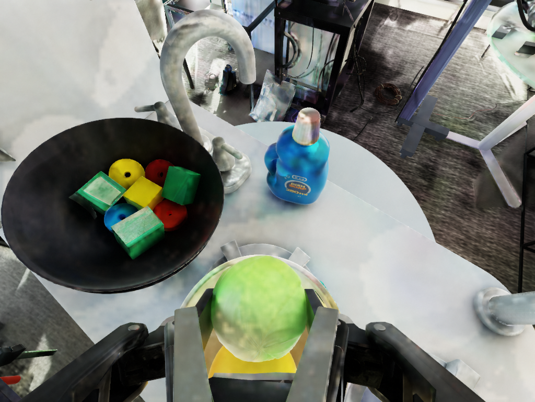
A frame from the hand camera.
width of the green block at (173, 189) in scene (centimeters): 3.4
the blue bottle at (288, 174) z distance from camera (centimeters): 25.0
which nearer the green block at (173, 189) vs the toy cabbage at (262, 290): toy cabbage
